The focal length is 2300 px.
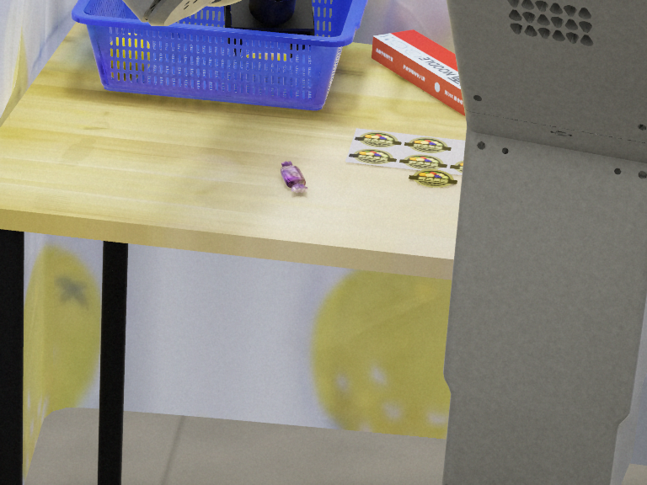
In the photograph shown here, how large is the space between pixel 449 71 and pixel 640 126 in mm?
857

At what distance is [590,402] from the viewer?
218.4 cm

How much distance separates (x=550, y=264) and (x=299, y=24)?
0.81 metres

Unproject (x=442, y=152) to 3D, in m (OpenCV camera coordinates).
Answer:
(0.143, -0.108, 2.761)

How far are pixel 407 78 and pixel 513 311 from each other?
33.35 inches

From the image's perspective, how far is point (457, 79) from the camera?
289.8 cm

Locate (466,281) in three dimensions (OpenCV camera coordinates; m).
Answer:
(0.135, 0.037, 2.174)

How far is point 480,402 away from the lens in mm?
2221

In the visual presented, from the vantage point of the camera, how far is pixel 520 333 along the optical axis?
7.147ft

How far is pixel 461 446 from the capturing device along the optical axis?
2.25 meters

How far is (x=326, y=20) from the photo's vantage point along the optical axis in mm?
3017

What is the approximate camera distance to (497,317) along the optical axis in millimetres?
2179

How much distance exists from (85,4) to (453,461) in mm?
880

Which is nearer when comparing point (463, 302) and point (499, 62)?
point (499, 62)

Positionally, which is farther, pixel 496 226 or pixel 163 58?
pixel 163 58

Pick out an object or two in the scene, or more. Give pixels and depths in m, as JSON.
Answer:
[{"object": "red noodle box", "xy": [424, 61], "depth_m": 2.949}, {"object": "blue plastic basket", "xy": [188, 48], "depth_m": 2.821}, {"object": "label sheet", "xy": [372, 153], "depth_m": 2.745}, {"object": "round label", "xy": [437, 179], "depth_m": 2.686}, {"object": "purple wrapped candy", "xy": [294, 181], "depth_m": 2.634}]

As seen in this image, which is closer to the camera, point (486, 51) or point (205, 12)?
point (486, 51)

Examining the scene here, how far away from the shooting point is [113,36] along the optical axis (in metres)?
2.82
